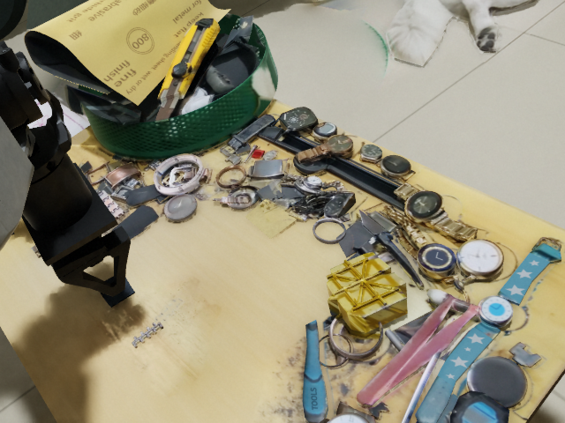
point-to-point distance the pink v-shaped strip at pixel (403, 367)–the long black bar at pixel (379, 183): 21.9cm
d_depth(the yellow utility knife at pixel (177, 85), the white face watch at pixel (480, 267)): 19.4cm
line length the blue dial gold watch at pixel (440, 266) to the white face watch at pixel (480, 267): 3.5cm
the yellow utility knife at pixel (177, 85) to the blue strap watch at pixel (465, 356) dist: 45.9cm
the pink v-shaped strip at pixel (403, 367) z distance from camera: 46.6cm
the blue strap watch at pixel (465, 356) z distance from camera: 46.5cm
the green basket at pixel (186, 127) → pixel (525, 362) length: 44.8cm
